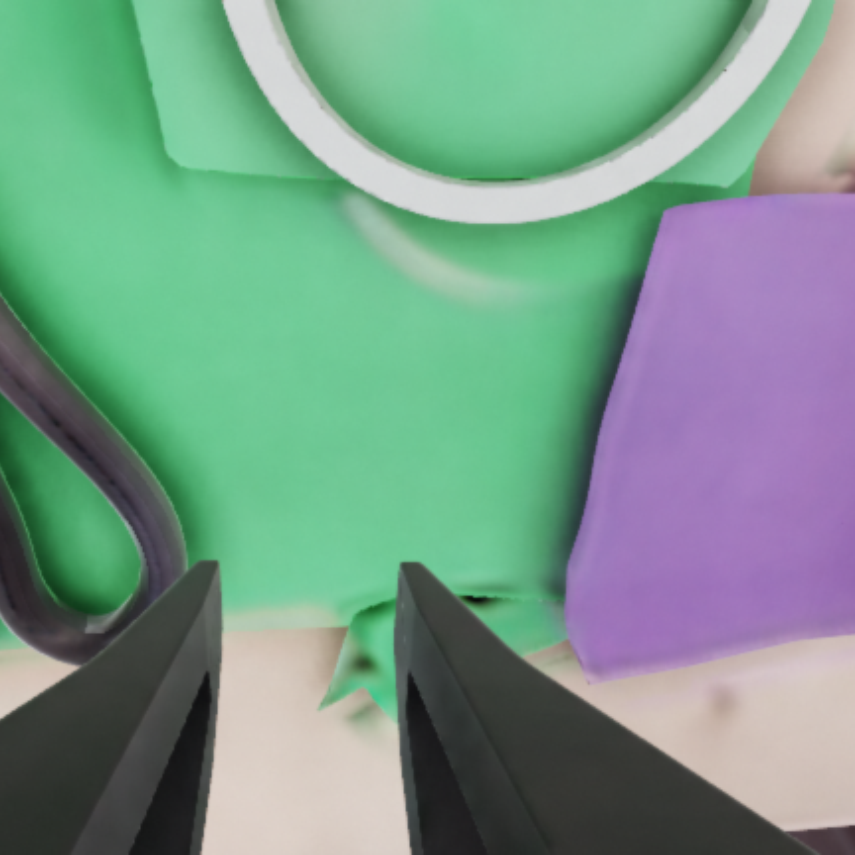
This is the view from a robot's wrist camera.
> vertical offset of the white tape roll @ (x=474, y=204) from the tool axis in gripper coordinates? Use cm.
4.3 centimeters up.
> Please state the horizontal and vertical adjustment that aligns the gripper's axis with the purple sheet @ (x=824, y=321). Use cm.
9.4 centimeters to the right, 1.9 centimeters up.
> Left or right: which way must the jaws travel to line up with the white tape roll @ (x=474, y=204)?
Right.
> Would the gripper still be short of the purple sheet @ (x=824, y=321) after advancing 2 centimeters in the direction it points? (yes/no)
Yes.
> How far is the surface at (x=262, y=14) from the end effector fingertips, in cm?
8.0 centimeters.
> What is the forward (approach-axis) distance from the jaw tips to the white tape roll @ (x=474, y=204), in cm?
4.0 centimeters.
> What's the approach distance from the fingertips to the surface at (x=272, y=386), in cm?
5.2 centimeters.
